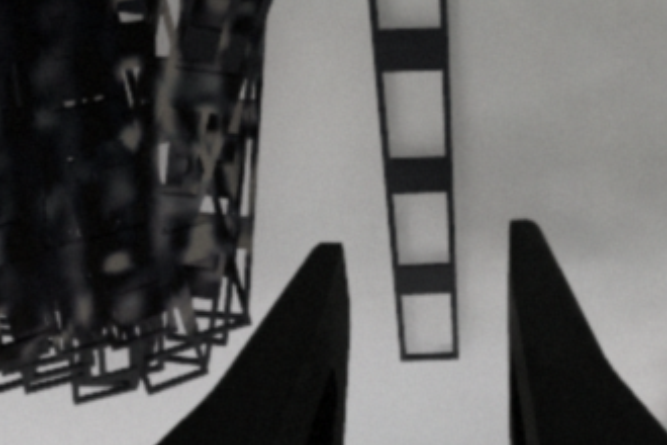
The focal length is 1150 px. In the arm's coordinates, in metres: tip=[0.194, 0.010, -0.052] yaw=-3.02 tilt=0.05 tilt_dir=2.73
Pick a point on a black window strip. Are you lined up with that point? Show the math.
Black window strip: at (435, 45)
Going straight down, the gripper lands at: (426, 161)
Gap right in the image ≈ 0.001 m
Gap up in the image ≈ 0.020 m
Image right, in the arm's axes = (cos(yaw), sin(yaw)) = (cos(-3.02), sin(-3.02)) = (-0.993, -0.121)
Image up, in the arm's axes = (-sin(yaw), cos(yaw)) = (0.121, -0.993)
Move = gap right × image right + gap up × image up = 0.001 × (-0.993, -0.121) + 0.020 × (0.121, -0.993) = (0.001, -0.020) m
Target = tip + move = (0.194, 0.010) + (0.001, -0.020) = (0.195, -0.010) m
Distance to move = √(0.001² + (-0.020)²) = 0.02002 m
Lined up (within 0.02 m)? 0.02002 ≥ 0.02, so no
